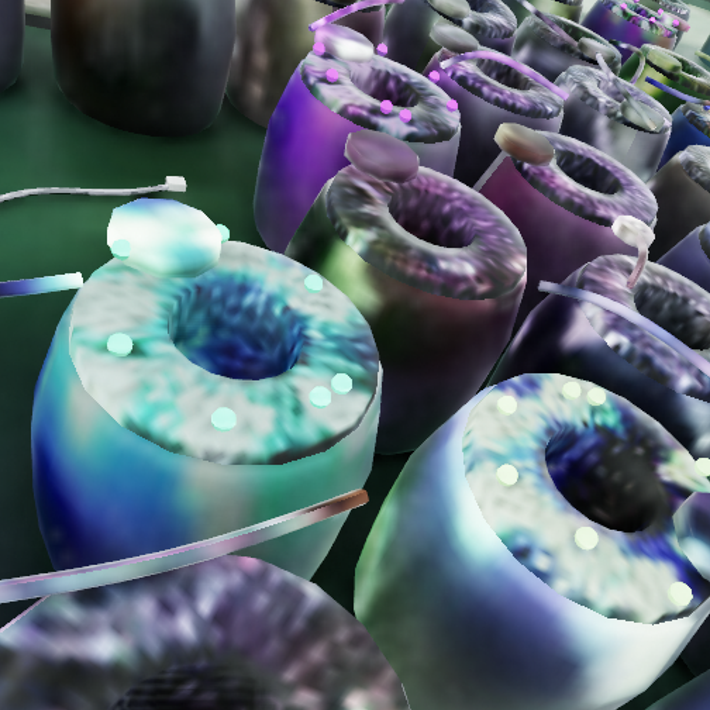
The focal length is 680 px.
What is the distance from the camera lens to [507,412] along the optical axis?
9.8 cm

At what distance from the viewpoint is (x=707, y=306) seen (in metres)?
0.146

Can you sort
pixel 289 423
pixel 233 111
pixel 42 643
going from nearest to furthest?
pixel 42 643 → pixel 289 423 → pixel 233 111

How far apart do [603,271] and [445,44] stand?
4.25 inches

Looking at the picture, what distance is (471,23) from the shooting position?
0.807ft

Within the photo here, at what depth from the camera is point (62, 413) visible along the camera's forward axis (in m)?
0.088

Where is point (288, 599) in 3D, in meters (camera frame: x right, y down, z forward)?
(-0.007, 0.025, 0.070)

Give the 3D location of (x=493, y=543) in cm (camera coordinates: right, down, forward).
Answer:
(1.8, 2.5, 8.7)

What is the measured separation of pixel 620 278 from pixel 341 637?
0.344 feet

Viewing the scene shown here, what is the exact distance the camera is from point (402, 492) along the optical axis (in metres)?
0.106

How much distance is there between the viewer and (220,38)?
0.206 m

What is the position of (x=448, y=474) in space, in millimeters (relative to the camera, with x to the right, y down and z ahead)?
(14, 17, 95)

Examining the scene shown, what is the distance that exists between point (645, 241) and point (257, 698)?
0.127 m

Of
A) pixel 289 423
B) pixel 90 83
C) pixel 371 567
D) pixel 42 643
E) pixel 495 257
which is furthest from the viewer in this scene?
pixel 90 83

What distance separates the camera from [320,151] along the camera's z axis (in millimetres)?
167

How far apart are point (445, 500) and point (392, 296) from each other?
0.139 feet

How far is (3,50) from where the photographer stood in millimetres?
198

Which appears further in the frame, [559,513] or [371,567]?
[371,567]

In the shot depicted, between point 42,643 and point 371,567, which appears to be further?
point 371,567

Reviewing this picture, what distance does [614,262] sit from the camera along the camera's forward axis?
0.484 feet

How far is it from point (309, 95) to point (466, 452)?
10.7 centimetres

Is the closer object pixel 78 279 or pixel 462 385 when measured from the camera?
pixel 78 279

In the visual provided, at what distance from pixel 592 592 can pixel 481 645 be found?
18 mm
